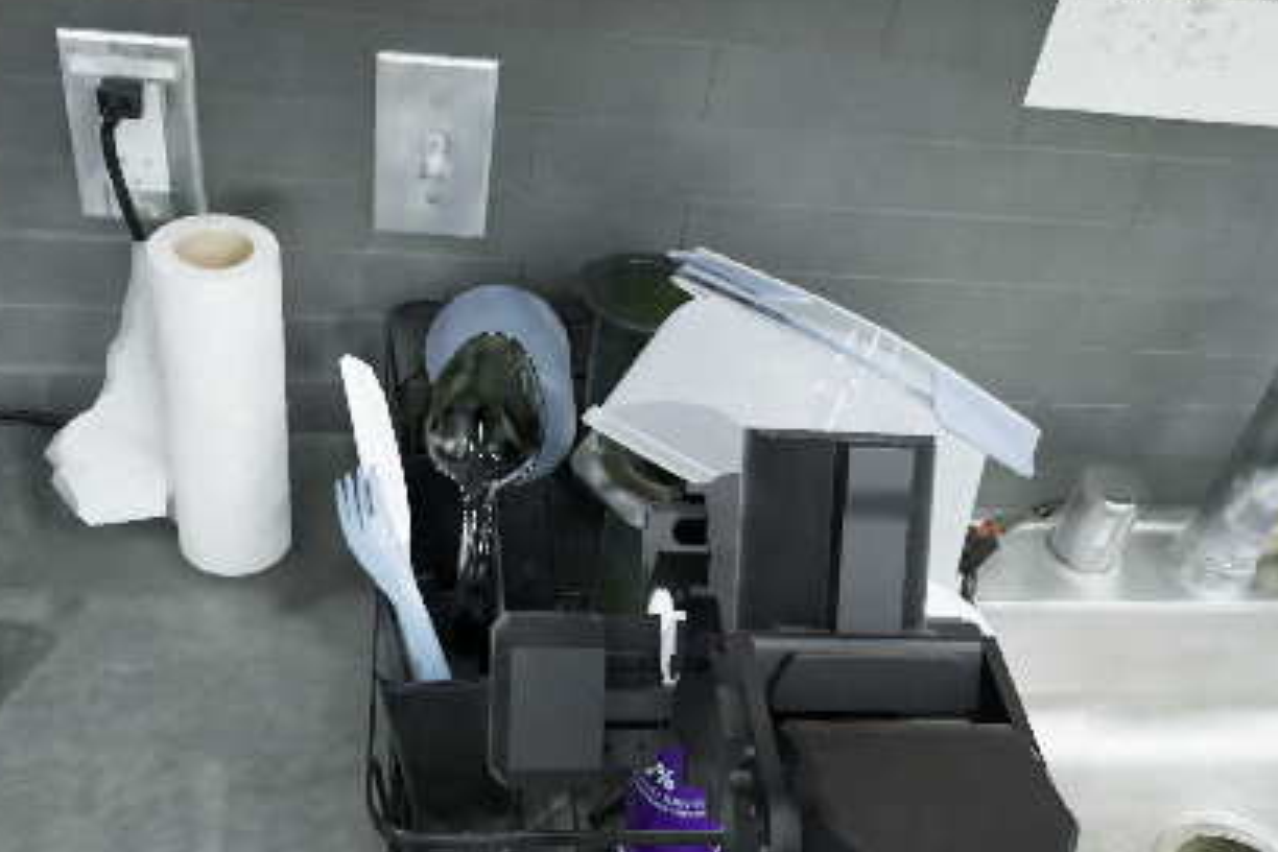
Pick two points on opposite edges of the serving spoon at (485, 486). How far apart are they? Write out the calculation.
Real size ≈ 11.5 cm
Endpoints: (485, 332), (485, 578)
Size in pixels = 578 − 332 = 246 px
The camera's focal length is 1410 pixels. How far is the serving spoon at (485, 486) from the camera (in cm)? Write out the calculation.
Distance = focal length × real size / size in pixels = 1410 × 11.5 / 246 = 65.9 cm
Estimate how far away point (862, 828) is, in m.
0.314
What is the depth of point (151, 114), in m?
0.769
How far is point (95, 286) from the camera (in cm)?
84.5
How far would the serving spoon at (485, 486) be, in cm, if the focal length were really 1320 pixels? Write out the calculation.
Distance = focal length × real size / size in pixels = 1320 × 11.5 / 246 = 61.7 cm
